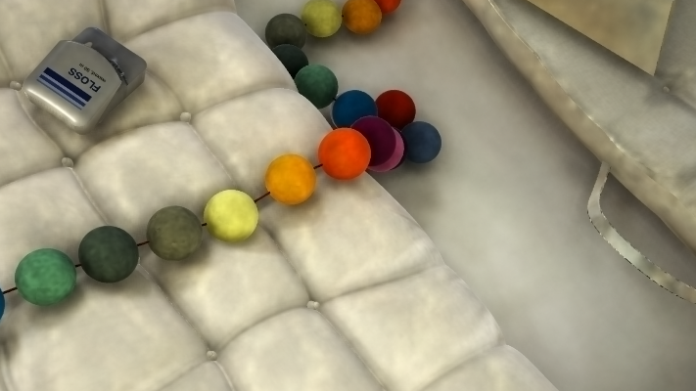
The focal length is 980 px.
Query: At what distance from the camera does the colourful felt ball garland at (102, 253) appear (centimeters)? Leave out the unit.
Result: 44.8
Query: Compared to pixel (96, 229), how much farther from the lens is pixel (152, 3) (centimeters)? Leave out the unit.
Result: 10.6
Query: Say the depth of pixel (162, 106). In centimeters, please. Leave out the unit.
Result: 53.3
Query: distance camera pixel (455, 369)
In centimeters, please. Leave out the unit.
Result: 47.7
Query: pixel (209, 114) or pixel (253, 357) nearer to camera
Result: pixel (253, 357)
Query: Estimate the camera's range to pixel (15, 149). In centimeters, please. Leave out the unit.
Result: 49.1
